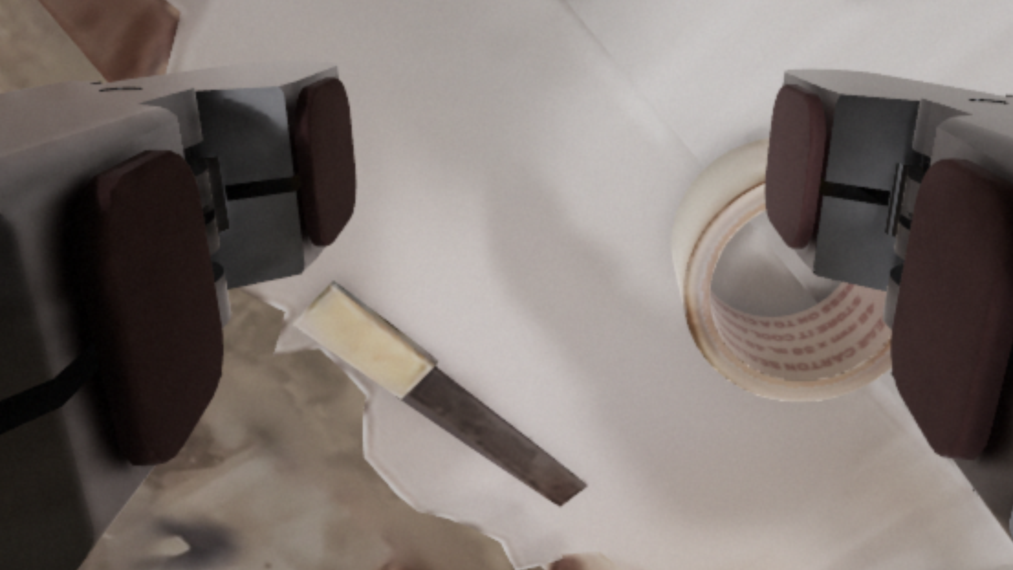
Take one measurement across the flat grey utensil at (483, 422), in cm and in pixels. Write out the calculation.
Actual size ~ 15.9 cm
Edge pixels: (311, 301), (581, 491)
Apparent size = sqrt((581 - 311)**2 + (491 - 301)**2) = 330 px
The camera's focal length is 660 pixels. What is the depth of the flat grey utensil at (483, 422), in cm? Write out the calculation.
Distance from the camera = focal length * actual size / apparent size = 660 * 15.9 / 330 = 31.8 cm
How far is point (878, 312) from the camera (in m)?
0.26
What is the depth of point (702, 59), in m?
0.26
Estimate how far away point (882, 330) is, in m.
0.25
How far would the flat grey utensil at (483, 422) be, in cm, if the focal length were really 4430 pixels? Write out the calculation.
Distance from the camera = focal length * actual size / apparent size = 4430 * 15.9 / 330 = 213.4 cm
